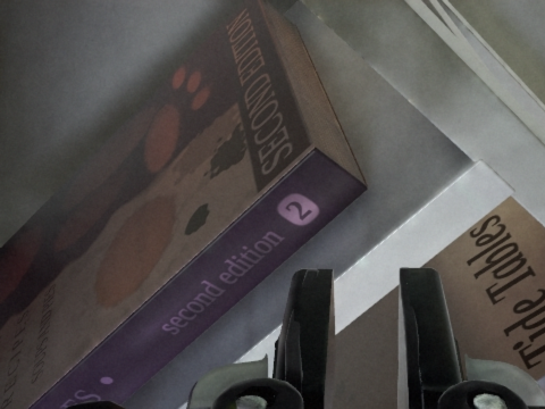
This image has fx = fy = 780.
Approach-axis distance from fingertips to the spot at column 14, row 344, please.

12.1 cm

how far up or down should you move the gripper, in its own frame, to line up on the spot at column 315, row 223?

down 1.7 cm

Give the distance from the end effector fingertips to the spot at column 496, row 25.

28.8 cm

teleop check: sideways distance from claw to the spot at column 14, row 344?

left 13.1 cm

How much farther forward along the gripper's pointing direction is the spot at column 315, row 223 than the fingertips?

8.8 cm

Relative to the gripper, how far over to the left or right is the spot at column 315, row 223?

left 1.6 cm

